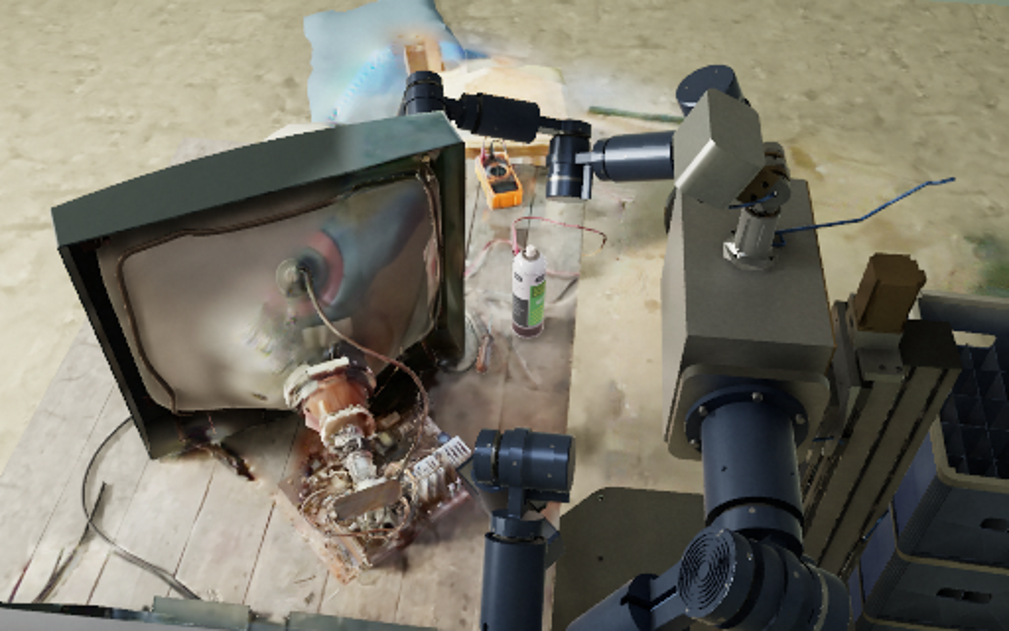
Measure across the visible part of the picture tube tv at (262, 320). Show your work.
True size ≈ 55.0 cm
Edge pixels: (103, 352), (465, 280)
Apparent size = √((465 − 103)² + (352 − 280)²) = 369 px
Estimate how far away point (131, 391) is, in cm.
152.2
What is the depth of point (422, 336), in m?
1.564
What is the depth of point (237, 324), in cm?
127.1
